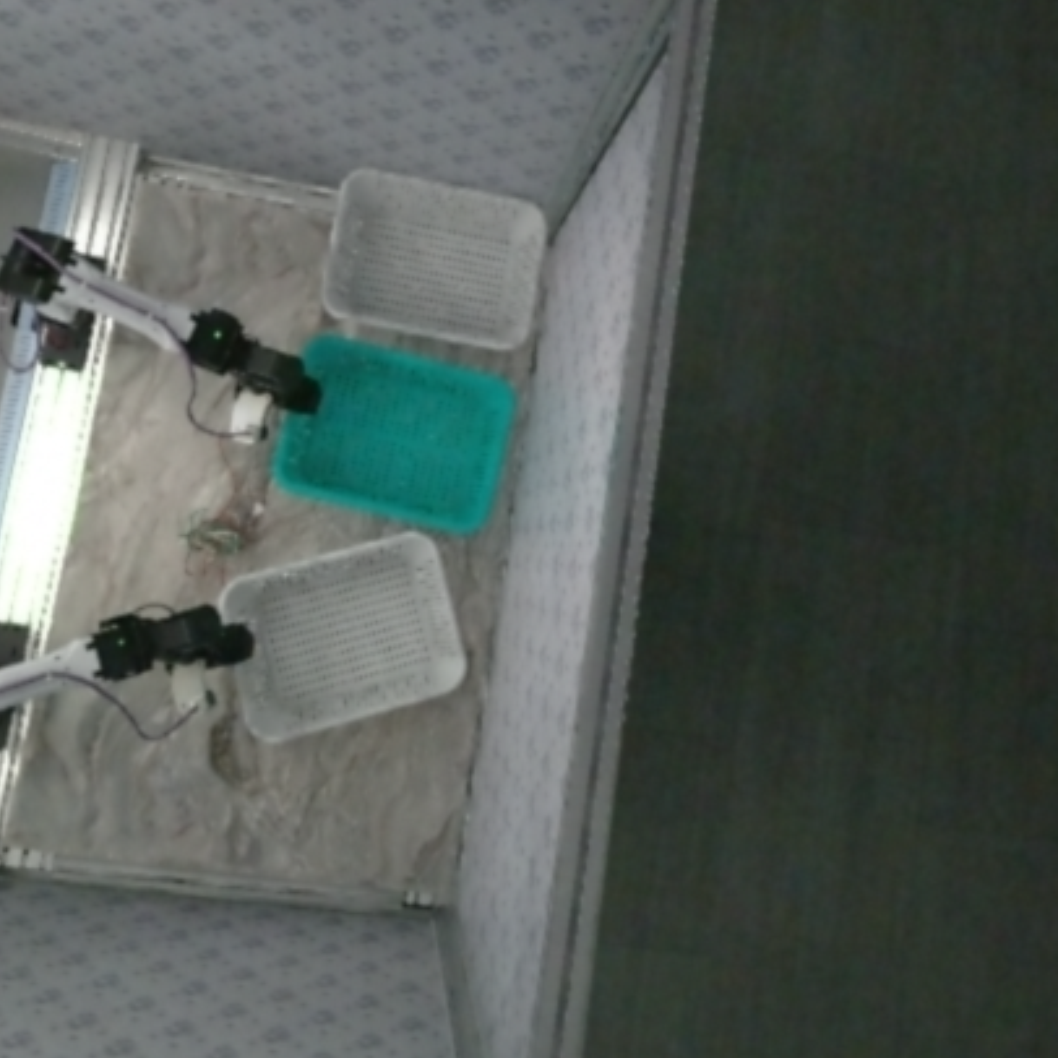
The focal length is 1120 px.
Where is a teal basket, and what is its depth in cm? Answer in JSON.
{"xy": [389, 501], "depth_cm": 188.0}
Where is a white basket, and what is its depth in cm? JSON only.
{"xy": [238, 595], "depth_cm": 179.6}
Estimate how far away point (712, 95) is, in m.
2.972
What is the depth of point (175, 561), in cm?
185.7
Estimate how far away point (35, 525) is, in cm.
183.2
